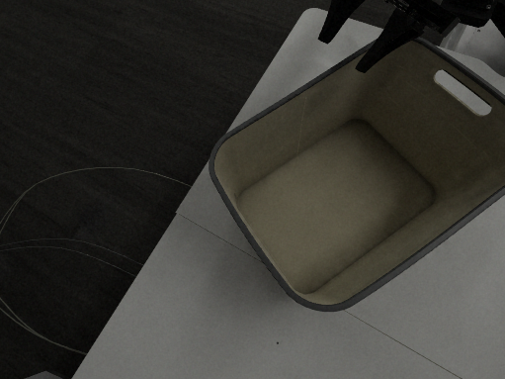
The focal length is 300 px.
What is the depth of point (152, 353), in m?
0.512
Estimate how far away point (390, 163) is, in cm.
58.0
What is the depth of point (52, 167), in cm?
152.7
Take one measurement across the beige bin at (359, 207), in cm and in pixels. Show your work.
Actual size ≈ 38.1 cm
Opposite edges: (251, 246), (488, 82)
Apparent size = √((488 - 251)² + (246 - 82)²) = 288 px
